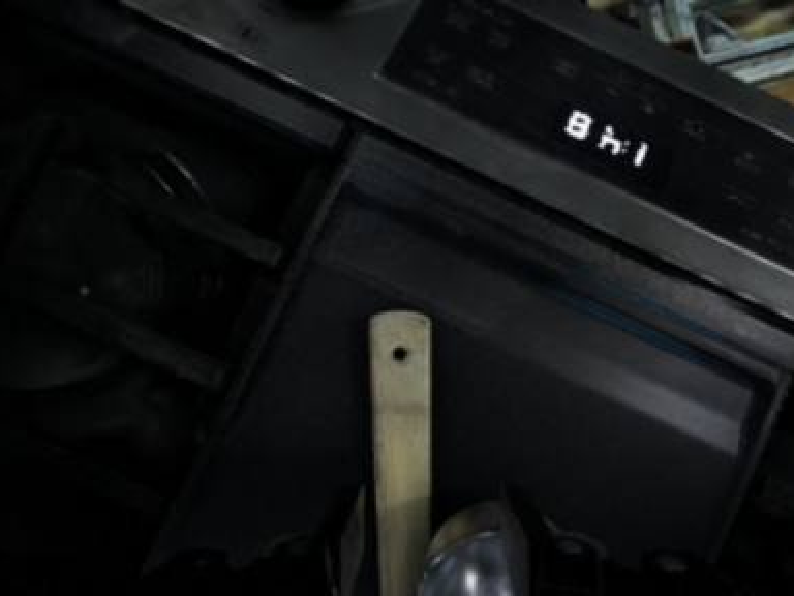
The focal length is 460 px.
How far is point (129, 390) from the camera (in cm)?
24.3
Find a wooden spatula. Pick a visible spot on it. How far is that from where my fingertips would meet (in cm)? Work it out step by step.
Where the fingertips would meet: at (430, 514), depth ≈ 14.4 cm
Wooden spatula: at (393, 423), depth ≈ 19.6 cm
Ahead = object depth - fingertip depth = 19.6 - 14.4 = 5.2 cm
Right of the fingertips ≈ -1.5 cm
Down from the fingertips ≈ -1.5 cm
Total distance = √(ahead² + right² + down²) = √(5.2² + (-1.5)² + (-1.5)²) = 5.6 cm
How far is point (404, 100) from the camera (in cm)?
23.1
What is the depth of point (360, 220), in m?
0.21
